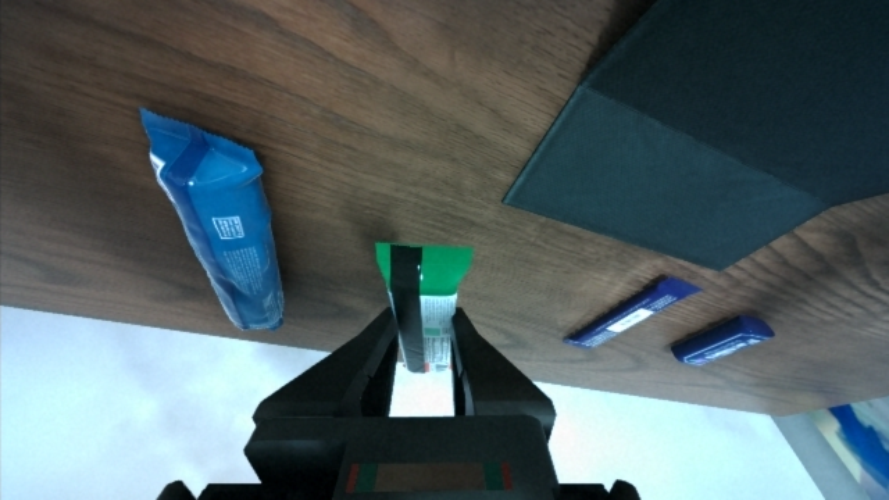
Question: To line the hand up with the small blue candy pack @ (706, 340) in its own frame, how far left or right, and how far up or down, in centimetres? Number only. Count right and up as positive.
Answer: [28.8, -12.8]

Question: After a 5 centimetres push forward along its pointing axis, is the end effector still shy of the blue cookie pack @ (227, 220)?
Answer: No

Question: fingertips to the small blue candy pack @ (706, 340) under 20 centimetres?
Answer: No

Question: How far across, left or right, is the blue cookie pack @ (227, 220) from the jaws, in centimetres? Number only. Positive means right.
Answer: -10.0

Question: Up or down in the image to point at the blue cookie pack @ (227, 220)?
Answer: up

